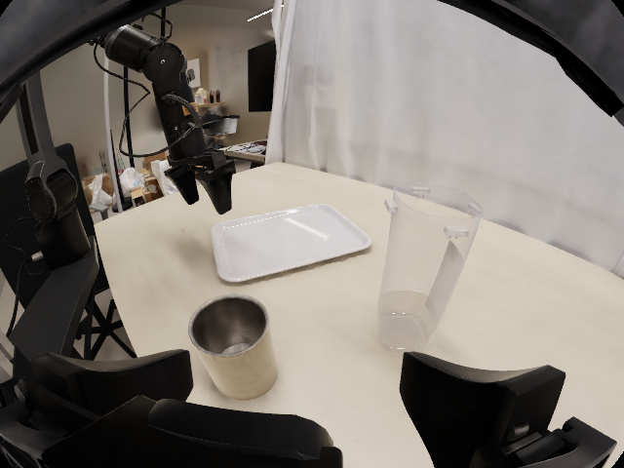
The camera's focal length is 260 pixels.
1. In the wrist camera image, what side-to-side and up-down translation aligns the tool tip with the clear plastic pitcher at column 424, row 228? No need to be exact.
Right 3 inches, then up 3 inches.
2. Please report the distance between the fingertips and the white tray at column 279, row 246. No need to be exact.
Approximately 14 inches.
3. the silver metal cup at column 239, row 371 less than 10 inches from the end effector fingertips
Yes.
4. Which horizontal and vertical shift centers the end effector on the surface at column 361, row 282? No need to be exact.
Right 3 inches, then up 0 inches.
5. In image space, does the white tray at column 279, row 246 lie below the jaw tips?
No.
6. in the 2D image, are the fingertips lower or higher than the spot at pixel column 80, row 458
Higher.
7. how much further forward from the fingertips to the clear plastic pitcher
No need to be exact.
Approximately 3 inches.
